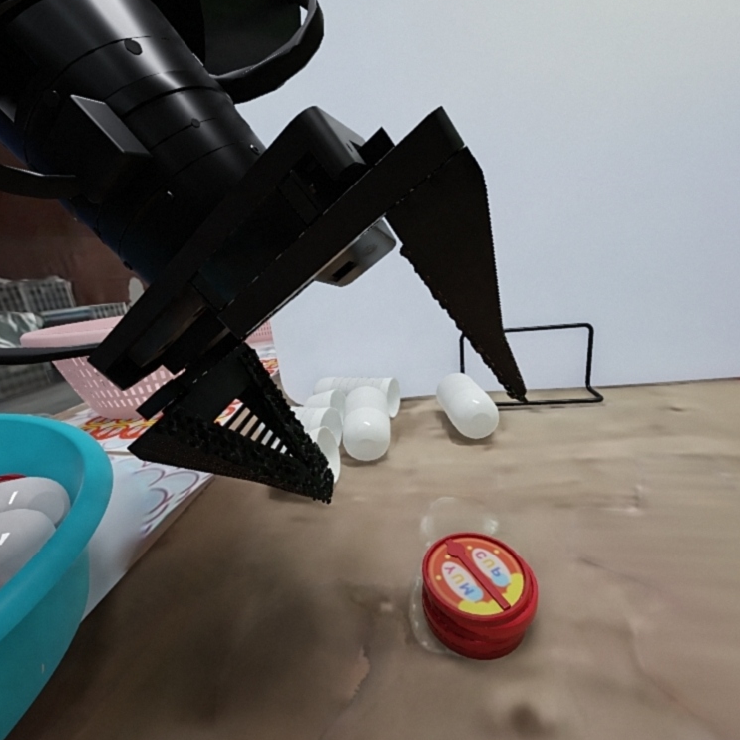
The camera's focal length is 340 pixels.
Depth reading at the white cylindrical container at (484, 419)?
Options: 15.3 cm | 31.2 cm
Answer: 31.2 cm
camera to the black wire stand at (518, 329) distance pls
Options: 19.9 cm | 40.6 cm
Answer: 40.6 cm
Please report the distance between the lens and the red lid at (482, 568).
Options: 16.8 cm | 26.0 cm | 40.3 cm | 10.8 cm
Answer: 16.8 cm
